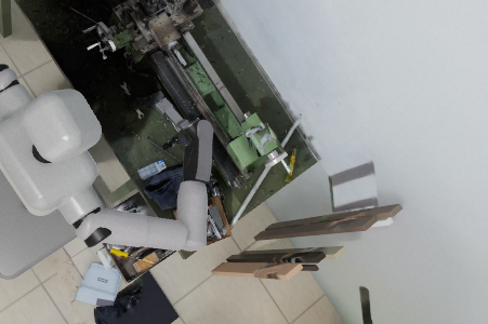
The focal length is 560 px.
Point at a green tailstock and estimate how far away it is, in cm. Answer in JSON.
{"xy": [248, 146], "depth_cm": 184.2}
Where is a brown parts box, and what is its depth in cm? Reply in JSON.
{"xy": [219, 205], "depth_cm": 194.8}
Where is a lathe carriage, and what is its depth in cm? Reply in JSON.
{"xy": [141, 15], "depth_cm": 180.5}
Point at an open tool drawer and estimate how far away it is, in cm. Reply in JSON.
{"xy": [127, 275], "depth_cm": 201.4}
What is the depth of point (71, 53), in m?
1.96
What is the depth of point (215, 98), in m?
1.98
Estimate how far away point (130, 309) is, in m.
2.61
